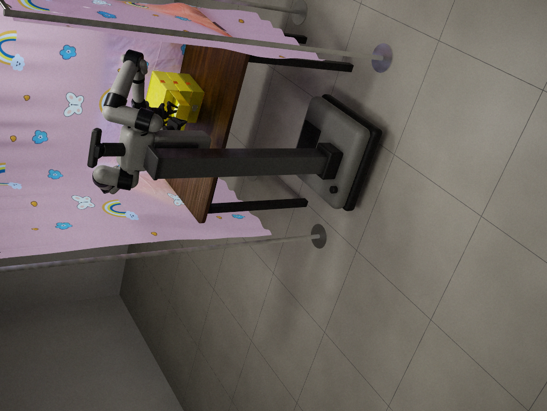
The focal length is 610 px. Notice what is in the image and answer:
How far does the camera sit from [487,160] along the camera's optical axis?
8.824 feet

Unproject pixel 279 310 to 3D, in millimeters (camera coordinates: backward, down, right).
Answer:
(-4060, 695, 37)

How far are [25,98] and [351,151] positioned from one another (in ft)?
5.479

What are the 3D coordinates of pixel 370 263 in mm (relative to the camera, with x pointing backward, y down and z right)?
(-3327, 313, 529)

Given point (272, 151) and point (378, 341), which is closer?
point (272, 151)

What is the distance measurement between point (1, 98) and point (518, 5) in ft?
7.978

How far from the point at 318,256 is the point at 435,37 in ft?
4.749

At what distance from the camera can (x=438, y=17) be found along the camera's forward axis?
2869 millimetres

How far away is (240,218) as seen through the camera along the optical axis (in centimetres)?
352.8

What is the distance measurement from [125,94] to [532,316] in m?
1.961

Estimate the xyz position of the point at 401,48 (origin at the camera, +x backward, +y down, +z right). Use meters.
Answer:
(-3.062, -0.787, 0.645)

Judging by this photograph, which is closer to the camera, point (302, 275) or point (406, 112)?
point (406, 112)

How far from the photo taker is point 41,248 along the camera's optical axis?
2.772m

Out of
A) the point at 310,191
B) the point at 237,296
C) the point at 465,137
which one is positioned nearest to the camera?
the point at 465,137

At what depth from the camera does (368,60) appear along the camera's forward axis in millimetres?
3260

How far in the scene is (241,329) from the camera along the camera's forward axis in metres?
4.462

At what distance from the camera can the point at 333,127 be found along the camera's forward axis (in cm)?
320.9

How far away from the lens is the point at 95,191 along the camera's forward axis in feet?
10.852

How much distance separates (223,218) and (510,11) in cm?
180.7

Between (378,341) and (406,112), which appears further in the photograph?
(378,341)

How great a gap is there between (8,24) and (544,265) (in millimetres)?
2617

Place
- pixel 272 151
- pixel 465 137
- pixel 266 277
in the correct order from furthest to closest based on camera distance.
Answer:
pixel 266 277 > pixel 272 151 > pixel 465 137

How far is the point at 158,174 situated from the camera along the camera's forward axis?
2.628m
